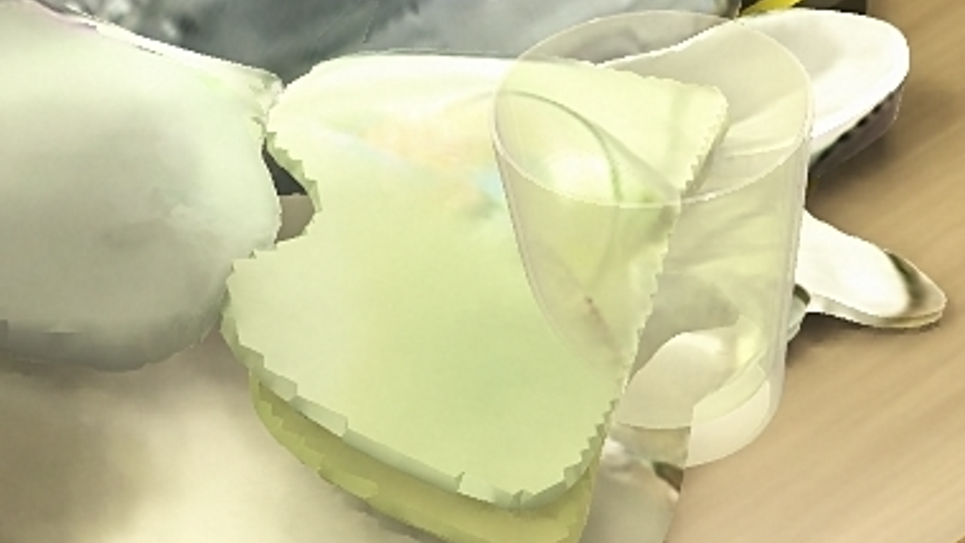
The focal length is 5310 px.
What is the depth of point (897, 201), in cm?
157.6
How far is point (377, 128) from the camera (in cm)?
148.7
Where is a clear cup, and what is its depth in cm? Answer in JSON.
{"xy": [722, 303], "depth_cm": 143.9}
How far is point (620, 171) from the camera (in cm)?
149.9
